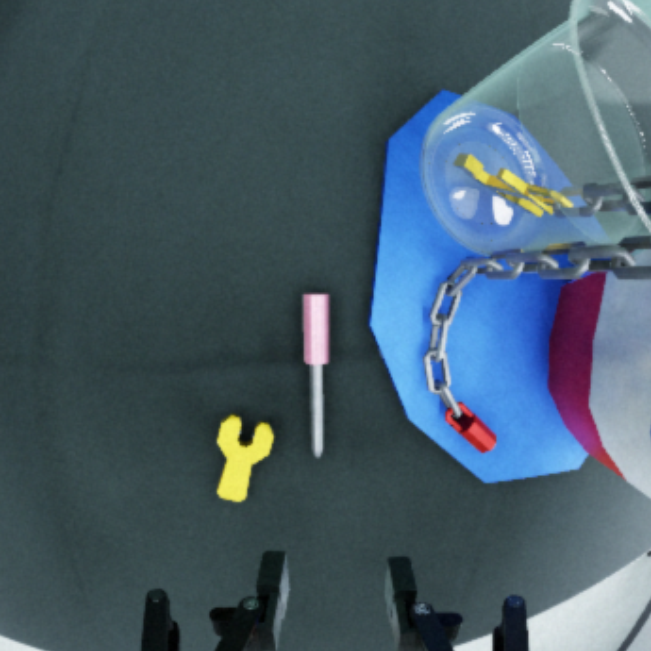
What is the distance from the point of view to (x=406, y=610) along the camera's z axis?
0.09m

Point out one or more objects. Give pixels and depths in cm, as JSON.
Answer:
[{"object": "chain", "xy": [470, 433], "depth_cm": 18.2}, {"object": "pink-handled grey rod", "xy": [316, 361], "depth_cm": 17.0}]

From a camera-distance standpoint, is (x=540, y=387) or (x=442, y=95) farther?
(x=540, y=387)

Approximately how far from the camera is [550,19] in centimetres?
18.8

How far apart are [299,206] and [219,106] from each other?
0.07m

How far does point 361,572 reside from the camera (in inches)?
7.98

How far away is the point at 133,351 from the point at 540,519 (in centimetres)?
29.7

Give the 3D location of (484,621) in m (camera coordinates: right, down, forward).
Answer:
(0.134, 0.259, 0.236)

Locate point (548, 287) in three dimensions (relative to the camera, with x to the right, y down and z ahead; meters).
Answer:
(0.133, -0.022, 0.198)

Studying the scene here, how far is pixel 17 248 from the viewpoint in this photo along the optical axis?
0.478 ft

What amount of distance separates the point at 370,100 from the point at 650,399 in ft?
0.63

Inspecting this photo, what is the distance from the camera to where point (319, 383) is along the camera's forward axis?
17.5 cm

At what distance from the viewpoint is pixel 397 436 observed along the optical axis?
195 mm

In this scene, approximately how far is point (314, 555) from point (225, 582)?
5.8 cm

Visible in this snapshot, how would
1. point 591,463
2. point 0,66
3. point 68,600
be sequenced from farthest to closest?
point 591,463 > point 68,600 > point 0,66

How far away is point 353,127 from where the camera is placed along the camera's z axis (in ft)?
0.56

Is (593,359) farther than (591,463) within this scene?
No

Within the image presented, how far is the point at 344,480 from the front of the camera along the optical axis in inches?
7.57
